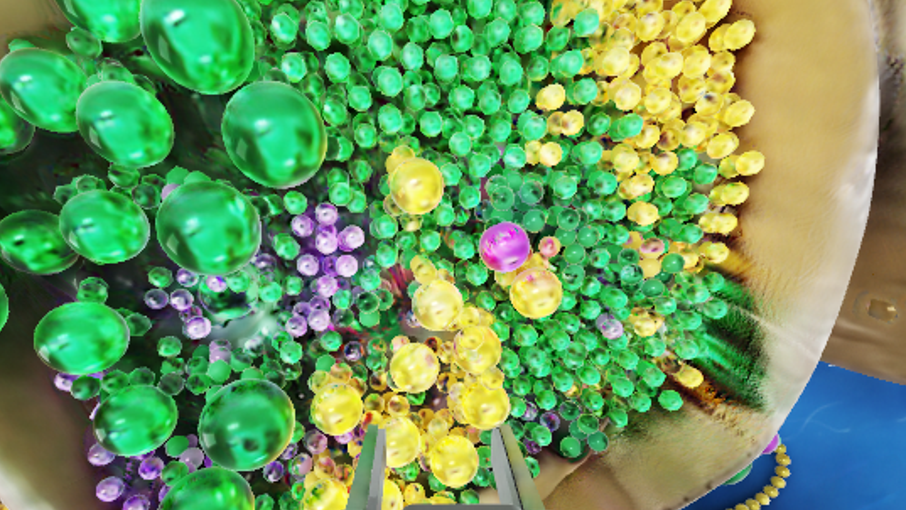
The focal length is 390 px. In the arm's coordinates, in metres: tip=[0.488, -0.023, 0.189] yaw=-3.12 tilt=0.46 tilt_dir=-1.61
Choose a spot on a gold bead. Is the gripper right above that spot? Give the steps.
Gold bead: pixel (419, 176)
Where the gripper would land: (425, 395)
Gap right in the picture: about -0.006 m
Gap up in the picture: about 0.123 m
Picture right, in the arm's axes = (cos(yaw), sin(yaw)) = (cos(-3.12), sin(-3.12)) = (-1.000, -0.022)
Picture up, in the arm's axes = (-sin(yaw), cos(yaw)) = (0.022, -1.000)
Move = gap right * picture right + gap up * picture up = -0.006 * (-1.000, -0.022) + 0.123 * (0.022, -1.000) = (0.009, -0.123) m
Goal = tip + move = (0.488, -0.023) + (0.009, -0.123) = (0.497, -0.146) m
Distance to move = sqrt(0.009^2 + (-0.123)^2) = 0.123 m
Lined up (within 0.02 m)? 0.123 >= 0.02, so no
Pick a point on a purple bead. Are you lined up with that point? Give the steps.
Purple bead: pixel (503, 237)
Where the gripper would land: (425, 395)
Gap right in the picture: about 0.041 m
Gap up in the picture: about 0.097 m
Picture right, in the arm's axes = (cos(yaw), sin(yaw)) = (cos(-3.12), sin(-3.12)) = (-1.000, -0.022)
Picture up, in the arm's axes = (-sin(yaw), cos(yaw)) = (0.022, -1.000)
Move = gap right * picture right + gap up * picture up = 0.041 * (-1.000, -0.022) + 0.097 * (0.022, -1.000) = (-0.039, -0.098) m
Goal = tip + move = (0.488, -0.023) + (-0.039, -0.098) = (0.449, -0.121) m
Distance to move = sqrt((-0.039)^2 + (-0.098)^2) = 0.105 m
Lined up (within 0.02 m)? 0.105 >= 0.02, so no
